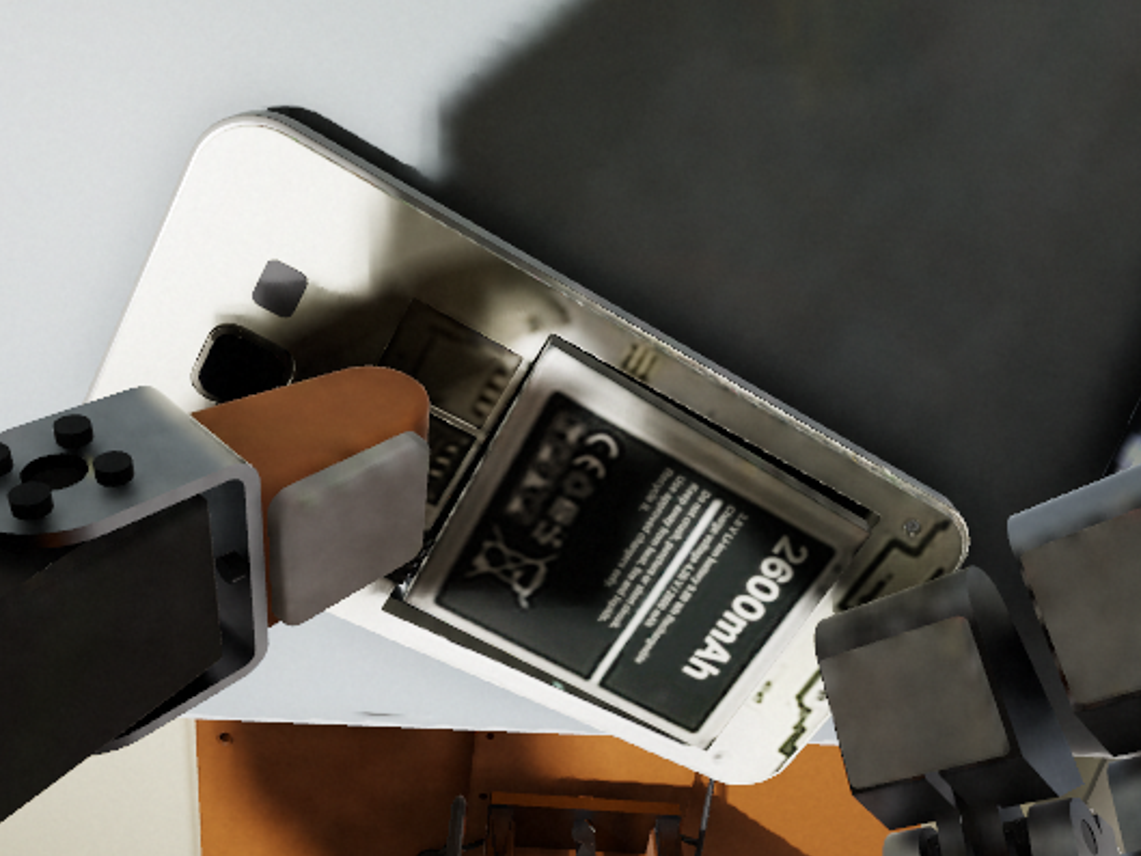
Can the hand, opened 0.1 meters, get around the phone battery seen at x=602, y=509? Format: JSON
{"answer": true}
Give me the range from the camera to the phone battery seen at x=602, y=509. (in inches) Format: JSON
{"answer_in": 6.3}
